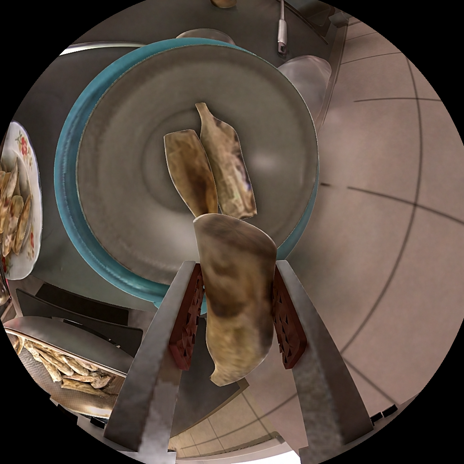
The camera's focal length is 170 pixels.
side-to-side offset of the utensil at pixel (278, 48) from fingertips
Estimate: 77 millimeters right.
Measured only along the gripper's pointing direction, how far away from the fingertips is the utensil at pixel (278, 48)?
Estimated 191 millimeters.
